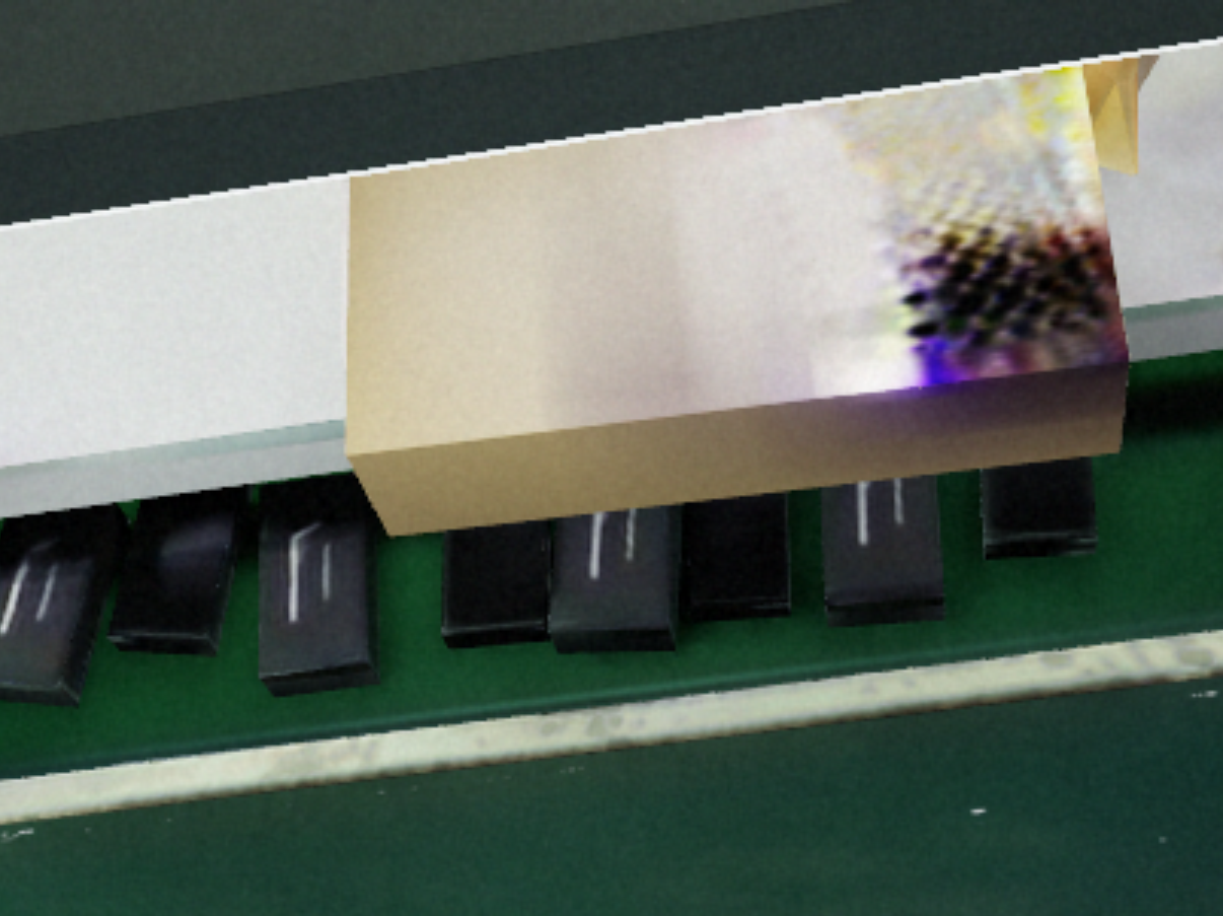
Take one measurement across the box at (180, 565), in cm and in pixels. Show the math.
Real size ≈ 9.1 cm
Opposite edges: (128, 554), (233, 578)
Size in pixels = √((233 - 128)² + (578 - 554)²) = 108 px
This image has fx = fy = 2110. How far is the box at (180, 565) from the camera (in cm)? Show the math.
Distance = focal length × real size / size in pixels = 2110 × 9.1 / 108 = 177.8 cm
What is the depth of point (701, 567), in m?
1.657
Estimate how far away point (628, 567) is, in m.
1.647
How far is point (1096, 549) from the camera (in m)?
1.637
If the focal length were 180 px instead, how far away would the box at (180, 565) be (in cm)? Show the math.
Distance = focal length × real size / size in pixels = 180 × 9.1 / 108 = 15.2 cm
